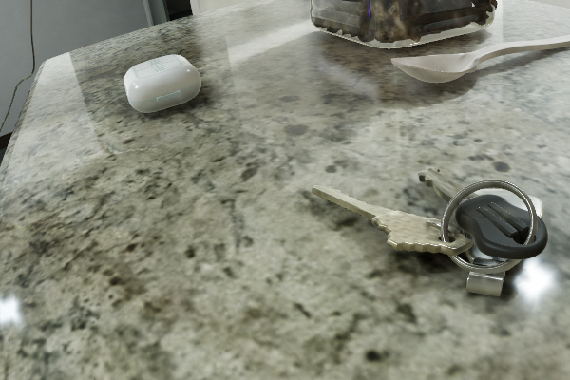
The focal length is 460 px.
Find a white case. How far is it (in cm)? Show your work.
Position in the image: (182, 85)
Edge pixels: (126, 94), (198, 71)
Apparent size = √((198 − 126)² + (94 − 71)²) = 76 px
Physical size ≈ 4.3 cm
Depth = focal length × physical size ÷ apparent size = 460 × 4.3 ÷ 76 = 26.0 cm
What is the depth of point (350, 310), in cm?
11.1
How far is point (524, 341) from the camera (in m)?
0.093
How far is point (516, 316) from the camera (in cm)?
10.0
